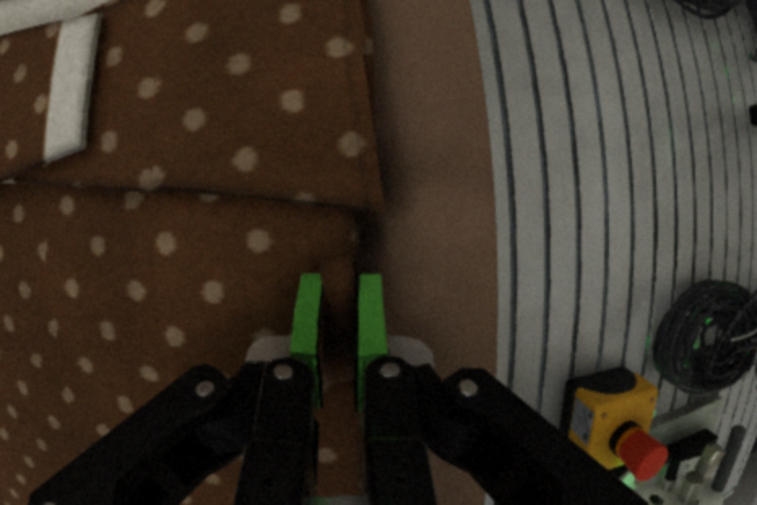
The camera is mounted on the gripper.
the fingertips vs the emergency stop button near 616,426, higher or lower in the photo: higher
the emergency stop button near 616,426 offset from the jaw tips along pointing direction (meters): 0.026
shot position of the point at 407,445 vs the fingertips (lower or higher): lower
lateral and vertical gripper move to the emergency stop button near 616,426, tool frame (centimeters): right: 21.6; down: 16.0
